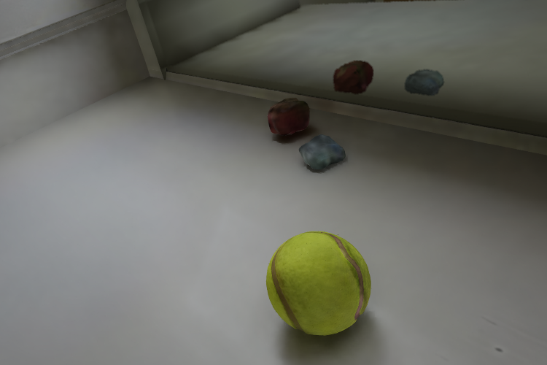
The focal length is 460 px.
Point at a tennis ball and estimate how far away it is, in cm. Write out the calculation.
Position in the image: (335, 277)
Endpoints: (305, 232), (331, 334)
Size in the image = sqrt((331 - 305)**2 + (334 - 232)**2) = 105 px
Real size ~ 6.1 cm
Depth = focal length * real size / size in the image = 460 * 6.1 / 105 = 26.7 cm
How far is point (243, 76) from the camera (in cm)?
65.9
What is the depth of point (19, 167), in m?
0.681
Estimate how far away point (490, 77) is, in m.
0.385
